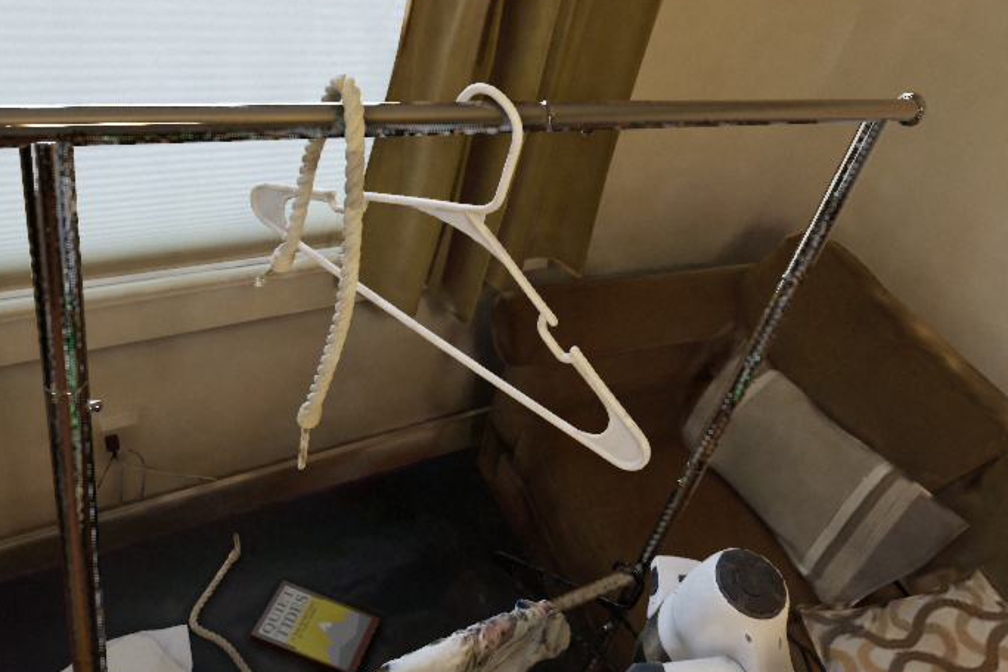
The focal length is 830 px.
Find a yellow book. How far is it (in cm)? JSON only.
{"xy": [304, 621], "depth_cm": 141.4}
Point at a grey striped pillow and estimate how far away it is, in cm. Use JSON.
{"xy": [834, 535], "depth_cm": 173.2}
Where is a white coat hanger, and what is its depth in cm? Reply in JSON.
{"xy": [623, 452], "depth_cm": 63.8}
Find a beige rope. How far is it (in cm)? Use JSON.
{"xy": [350, 259], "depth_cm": 53.6}
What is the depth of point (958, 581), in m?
1.60
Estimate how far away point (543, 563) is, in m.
1.88
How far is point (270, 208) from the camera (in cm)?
73.4
